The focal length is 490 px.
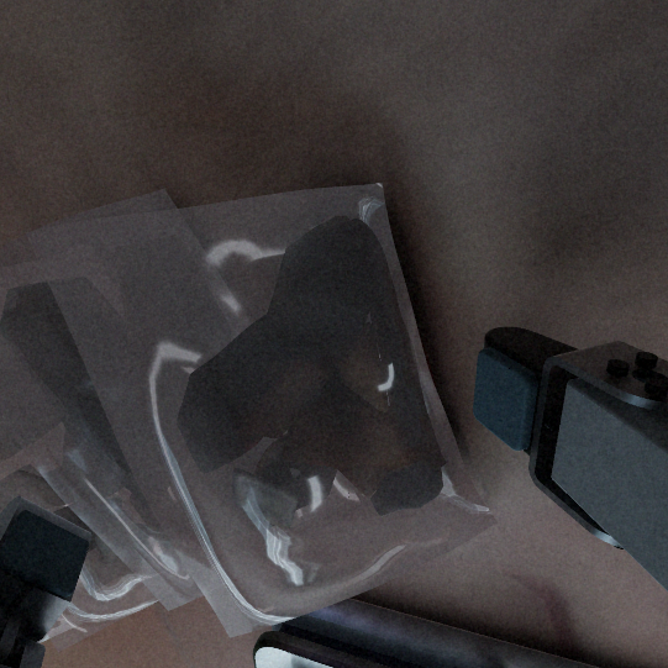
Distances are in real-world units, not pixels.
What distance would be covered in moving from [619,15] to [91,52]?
0.169m

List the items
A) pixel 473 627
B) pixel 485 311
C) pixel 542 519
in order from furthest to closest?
pixel 473 627, pixel 542 519, pixel 485 311

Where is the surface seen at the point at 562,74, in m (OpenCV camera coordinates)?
(0.061, -0.070, 0.128)

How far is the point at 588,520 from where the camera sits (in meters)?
0.110

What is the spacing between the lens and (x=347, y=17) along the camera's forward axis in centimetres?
13.8

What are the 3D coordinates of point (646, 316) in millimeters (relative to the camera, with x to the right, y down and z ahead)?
(91, -6, 146)

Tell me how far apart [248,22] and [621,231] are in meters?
0.129

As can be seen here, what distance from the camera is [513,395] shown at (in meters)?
0.119

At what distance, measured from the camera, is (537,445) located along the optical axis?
4.68 inches

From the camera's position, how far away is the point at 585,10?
121 millimetres

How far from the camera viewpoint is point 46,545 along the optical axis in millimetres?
137

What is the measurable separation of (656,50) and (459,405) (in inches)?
4.63

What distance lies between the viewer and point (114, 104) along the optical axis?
17.4 cm

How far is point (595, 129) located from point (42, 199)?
209 millimetres

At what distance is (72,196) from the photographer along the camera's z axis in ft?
0.648

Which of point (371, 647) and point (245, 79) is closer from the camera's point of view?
point (245, 79)

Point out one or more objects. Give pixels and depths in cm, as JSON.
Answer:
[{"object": "filled zip lock bag", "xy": [326, 457], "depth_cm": 14.5}]

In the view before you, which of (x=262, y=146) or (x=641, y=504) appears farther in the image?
(x=262, y=146)
